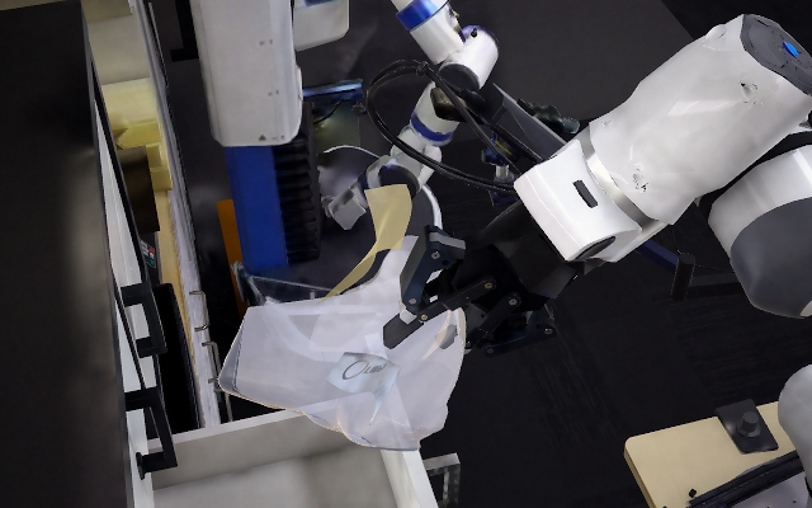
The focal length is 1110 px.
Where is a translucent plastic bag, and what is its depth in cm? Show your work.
Pixel: (273, 368)
Edges: (321, 426), (410, 198)
Apparent size = sqrt((410 - 321)^2 + (426 - 198)^2) = 245 px
Physical size: about 19.7 cm
Distance from the camera = focal length * physical size / apparent size = 1110 * 19.7 / 245 = 89.3 cm
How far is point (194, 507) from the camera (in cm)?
112.6
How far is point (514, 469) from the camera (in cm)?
271.3
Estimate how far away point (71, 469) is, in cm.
75.0
